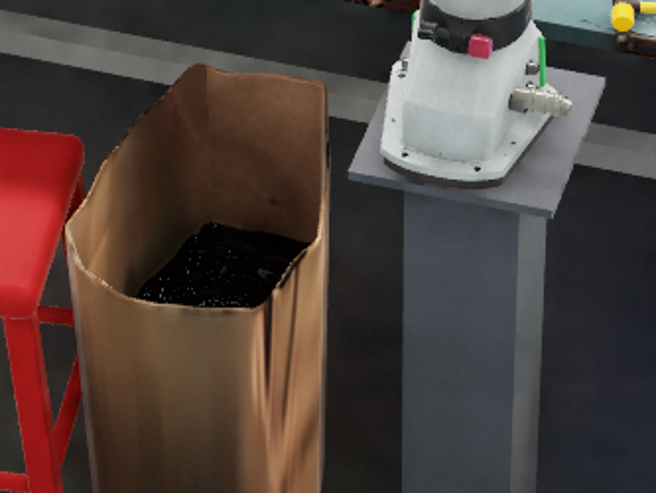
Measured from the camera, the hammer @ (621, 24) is 4.45 m away.
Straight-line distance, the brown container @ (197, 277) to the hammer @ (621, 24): 0.72 m.
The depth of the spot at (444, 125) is 4.24 m.
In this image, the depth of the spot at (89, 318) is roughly 4.61 m.
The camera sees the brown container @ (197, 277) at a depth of 4.90 m.
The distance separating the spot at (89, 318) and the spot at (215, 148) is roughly 0.39 m.
